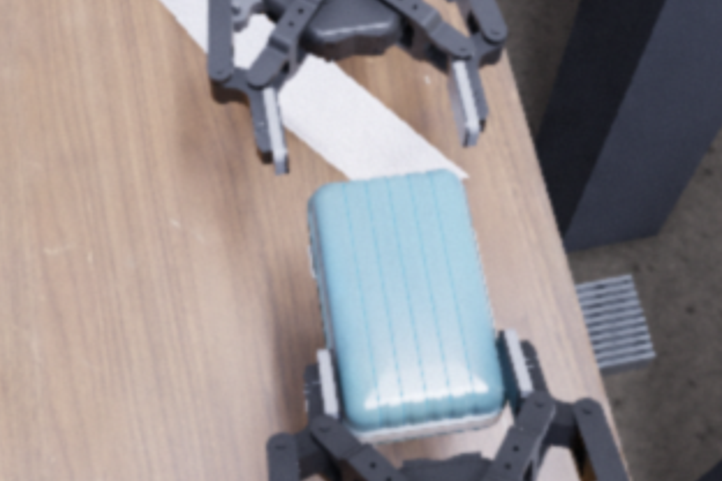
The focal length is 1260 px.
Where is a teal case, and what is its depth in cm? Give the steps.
Position in the image: (429, 380)
Endpoints: (380, 176), (430, 436)
Apparent size = √((430 − 380)² + (436 − 176)²) = 265 px
True size ≈ 11.8 cm
Depth = focal length × true size ÷ apparent size = 1260 × 11.8 ÷ 265 = 56.1 cm
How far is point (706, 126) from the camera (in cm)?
140.9
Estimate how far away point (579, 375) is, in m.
0.719
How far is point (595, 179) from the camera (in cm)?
147.9
